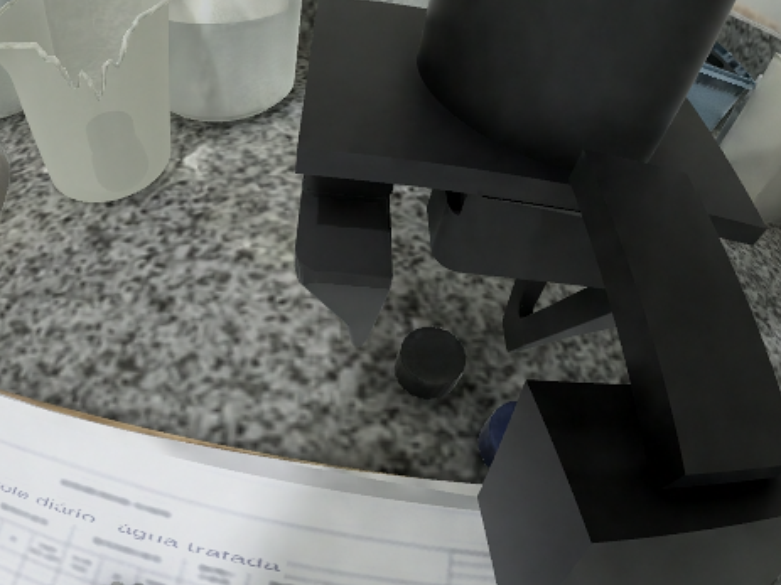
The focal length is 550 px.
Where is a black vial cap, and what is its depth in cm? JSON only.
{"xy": [441, 363], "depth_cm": 18.9}
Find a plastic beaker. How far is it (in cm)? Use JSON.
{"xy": [73, 68], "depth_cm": 24.0}
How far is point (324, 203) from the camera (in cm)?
12.0
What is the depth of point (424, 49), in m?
0.10
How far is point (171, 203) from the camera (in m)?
0.25
